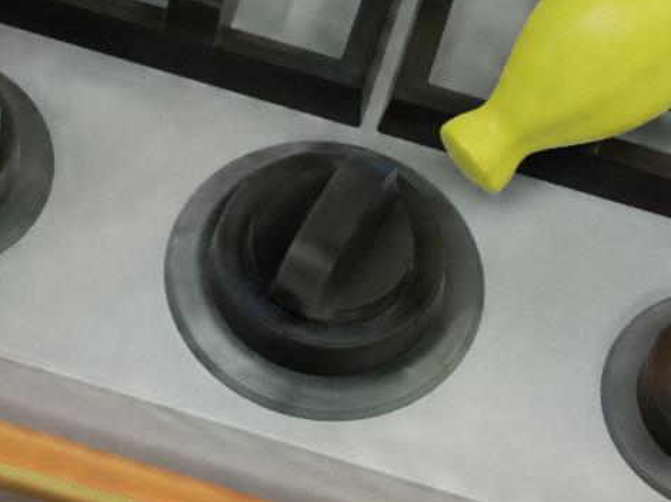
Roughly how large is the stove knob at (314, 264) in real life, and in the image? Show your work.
True span ≈ 4.4 cm
Edge pixels: (208, 271), (445, 256)
Apparent span = sqrt((445 - 208)^2 + (271 - 256)^2) = 237 px
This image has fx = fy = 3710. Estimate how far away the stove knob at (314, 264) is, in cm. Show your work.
Distance from the camera = focal length * true span / apparent span = 3710 * 4.4 / 237 = 68.9 cm
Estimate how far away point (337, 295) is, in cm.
68.3
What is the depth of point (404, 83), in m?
0.713
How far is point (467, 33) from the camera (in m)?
0.733
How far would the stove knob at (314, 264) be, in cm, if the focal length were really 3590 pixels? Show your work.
Distance from the camera = focal length * true span / apparent span = 3590 * 4.4 / 237 = 66.6 cm
